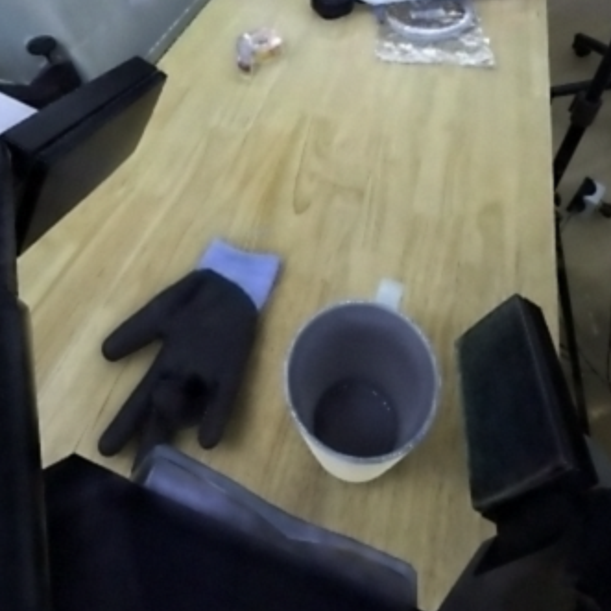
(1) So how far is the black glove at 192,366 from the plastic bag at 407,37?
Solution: roughly 492 mm
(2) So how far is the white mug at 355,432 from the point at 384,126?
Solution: roughly 325 mm
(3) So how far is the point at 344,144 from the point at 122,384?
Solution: roughly 315 mm
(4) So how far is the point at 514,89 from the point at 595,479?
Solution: roughly 579 mm
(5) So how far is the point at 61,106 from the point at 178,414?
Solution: roughly 340 mm
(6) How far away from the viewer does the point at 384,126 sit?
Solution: roughly 513 mm
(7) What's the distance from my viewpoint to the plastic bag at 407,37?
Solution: roughly 563 mm
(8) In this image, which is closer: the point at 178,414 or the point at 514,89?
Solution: the point at 178,414
